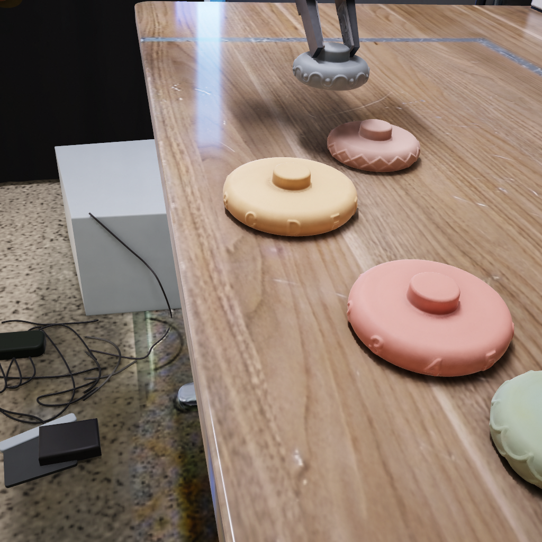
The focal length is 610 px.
Query: Tell me the distance from the viewpoint to the blue gray ring at <334, 57>. In inches, please. Digits only.
Result: 18.6
Query: Tell me the distance from the viewpoint to the pink ring at <382, 151>. In inches, please. Digits only.
Result: 18.8
Query: Tell me the distance from the viewpoint to the coral red ring at <463, 335>. In inches, please. Digits only.
Result: 11.7
Query: Tell me the distance from the viewpoint to the spot at <342, 530>. In inches, please. Digits only.
Result: 9.0
Query: Tell me the distance from the viewpoint to the spot at <77, 12>. In inches, please. Digits only.
Result: 75.7
Query: Tell me the distance from the viewpoint to the spot at <197, 153>. In inches, please. Digits only.
Result: 19.4
Query: camera to the spot at <17, 262> distance pls
In inches, please. Digits only.
Result: 72.5
Query: Checking: how far is the spot at <62, 267> from my camera right now? In inches, please. Digits only.
Result: 72.2
